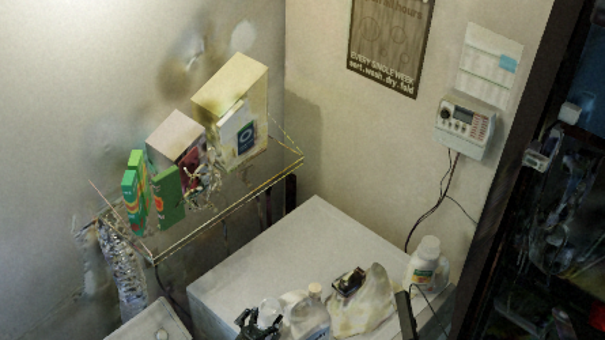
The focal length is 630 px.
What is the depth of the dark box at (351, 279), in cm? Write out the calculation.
Real size: about 11.6 cm
Endpoints: (337, 290), (364, 270)
Size in the image = sqrt((364 - 337)^2 + (290 - 270)^2) = 34 px
Depth = focal length * real size / size in the image = 630 * 11.6 / 34 = 214.9 cm
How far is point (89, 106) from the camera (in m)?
1.822
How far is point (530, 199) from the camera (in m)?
2.245
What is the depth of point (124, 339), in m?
2.008
